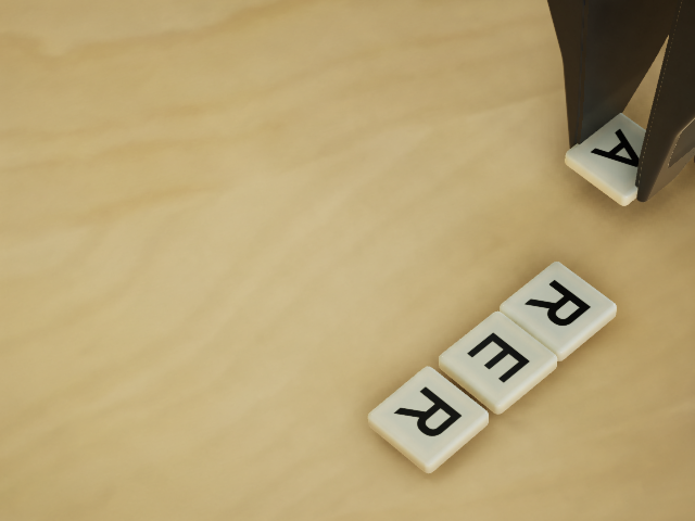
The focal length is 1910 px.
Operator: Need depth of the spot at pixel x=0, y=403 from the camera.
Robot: 41.6 cm
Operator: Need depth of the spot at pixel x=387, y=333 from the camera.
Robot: 42.1 cm
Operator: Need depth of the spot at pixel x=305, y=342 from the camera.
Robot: 42.1 cm
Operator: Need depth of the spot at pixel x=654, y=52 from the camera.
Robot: 43.6 cm
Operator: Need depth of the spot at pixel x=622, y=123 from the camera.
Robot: 44.0 cm
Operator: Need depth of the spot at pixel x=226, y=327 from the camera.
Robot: 42.5 cm
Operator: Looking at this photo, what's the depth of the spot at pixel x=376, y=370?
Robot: 41.5 cm
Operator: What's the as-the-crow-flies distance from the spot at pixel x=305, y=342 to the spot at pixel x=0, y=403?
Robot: 6.8 cm
